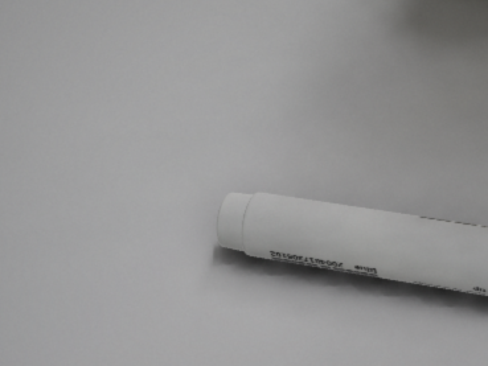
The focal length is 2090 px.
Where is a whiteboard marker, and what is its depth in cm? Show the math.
Location: (302, 229)
Edges: (415, 284), (426, 216)
Apparent size = √((426 − 415)² + (284 − 216)²) = 69 px
True size ≈ 1.5 cm
Distance = focal length × true size ÷ apparent size = 2090 × 1.5 ÷ 69 = 45.4 cm
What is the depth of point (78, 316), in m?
0.466
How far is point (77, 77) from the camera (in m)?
0.542
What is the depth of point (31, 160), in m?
0.514
